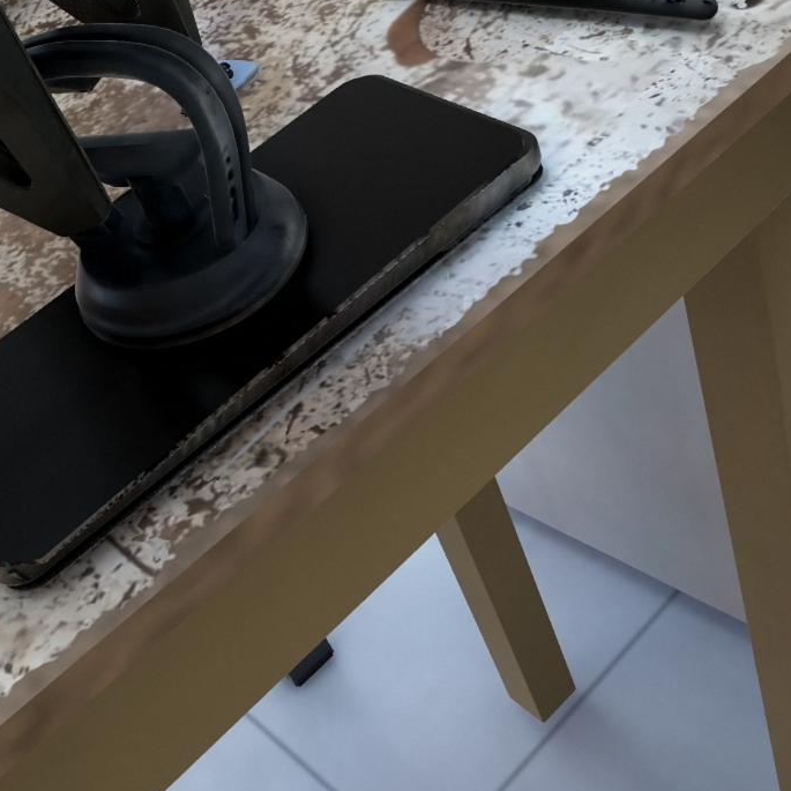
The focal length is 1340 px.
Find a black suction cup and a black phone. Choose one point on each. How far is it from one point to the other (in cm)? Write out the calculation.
Black suction cup: at (200, 189), depth ≈ 31.4 cm
Black phone: at (117, 415), depth ≈ 28.7 cm
Offset in the image plane ≈ 5.4 cm
Depth offset = 31.4 − 28.7 = 2.7 cm
Total distance = √(offset in the image plane² + depth offset²) = √(5.4² + 2.7²) = 6.0 cm
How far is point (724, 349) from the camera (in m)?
0.472
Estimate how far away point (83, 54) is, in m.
0.266
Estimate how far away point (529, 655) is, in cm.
96.0
